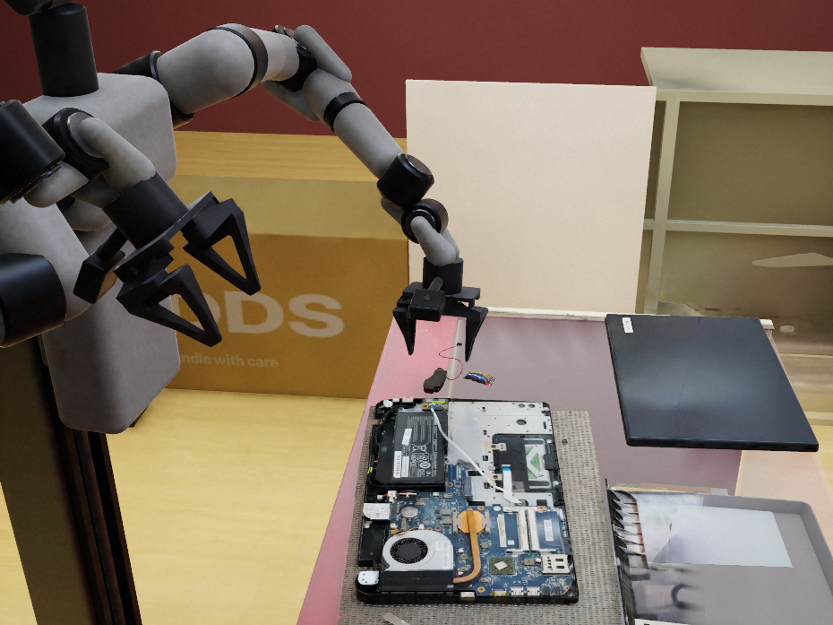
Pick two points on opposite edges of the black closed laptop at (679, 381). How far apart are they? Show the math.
Real span ≈ 24.7 cm
Opposite edges: (615, 380), (790, 385)
Apparent span = √((790 − 615)² + (385 − 380)²) = 175 px
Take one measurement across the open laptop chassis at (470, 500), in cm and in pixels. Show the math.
Real span ≈ 24.4 cm
Opposite edges: (363, 500), (564, 500)
Apparent span = 564 − 363 = 201 px
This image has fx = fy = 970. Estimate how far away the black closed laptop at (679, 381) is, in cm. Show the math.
Depth = focal length × real span ÷ apparent span = 970 × 24.7 ÷ 175 = 136.9 cm
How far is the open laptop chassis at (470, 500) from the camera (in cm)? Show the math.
Depth = focal length × real span ÷ apparent span = 970 × 24.4 ÷ 201 = 117.8 cm
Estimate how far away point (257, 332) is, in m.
2.905
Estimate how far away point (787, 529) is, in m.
1.151
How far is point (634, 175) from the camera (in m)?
2.580
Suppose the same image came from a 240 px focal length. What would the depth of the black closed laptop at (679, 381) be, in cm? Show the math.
Depth = focal length × real span ÷ apparent span = 240 × 24.7 ÷ 175 = 33.9 cm
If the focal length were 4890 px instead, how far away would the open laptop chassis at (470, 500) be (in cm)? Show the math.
Depth = focal length × real span ÷ apparent span = 4890 × 24.4 ÷ 201 = 593.6 cm
